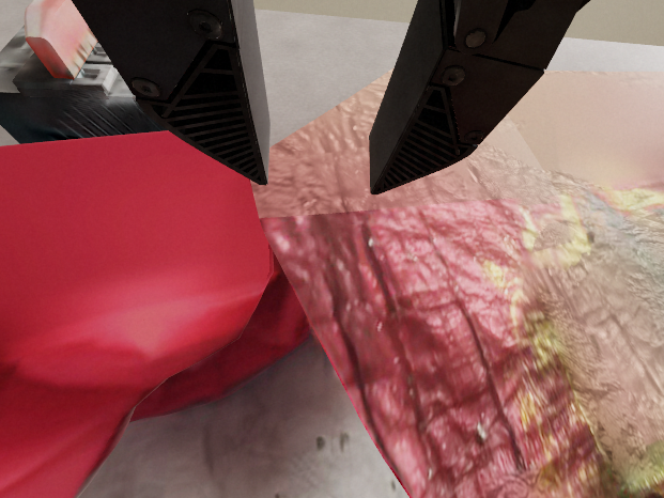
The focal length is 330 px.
Has point (375, 212) got more than 10 centimetres of space between it and the camera? (Y/N)
Y.
Can you tell how far point (493, 475) is from the camera? Report lengths in cm.
10.9 centimetres.
What's the z-distance of point (88, 41) from the camera? Report lengths in cm.
25.7 centimetres.
How far back from the lens is point (516, 432)? Report lengths in cm.
11.9 centimetres.
What is the depth value of point (541, 477)? Report lengths in cm.
11.5 centimetres.
